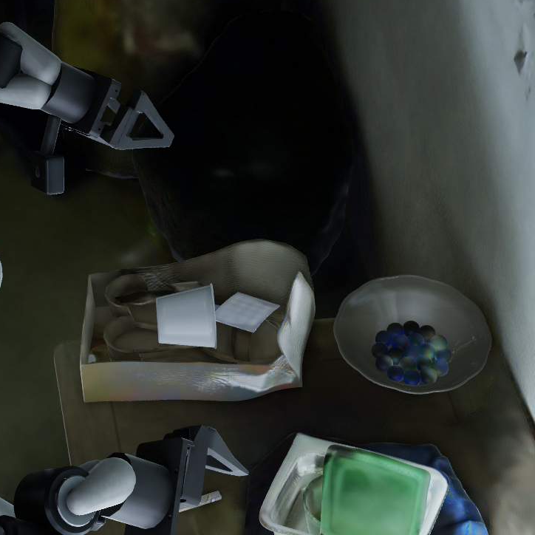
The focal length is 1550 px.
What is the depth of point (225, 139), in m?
2.670
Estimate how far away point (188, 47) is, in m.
2.778
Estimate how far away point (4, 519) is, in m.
1.241
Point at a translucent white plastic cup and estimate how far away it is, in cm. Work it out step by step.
Position in the image: (184, 328)
Edges: (157, 319), (215, 315)
Span in pixels = sqrt((215 - 157)**2 + (319 - 315)**2) = 58 px
Real span ~ 7.7 cm
Distance from the camera = focal length * real span / span in pixels = 1550 * 7.7 / 58 = 205.8 cm
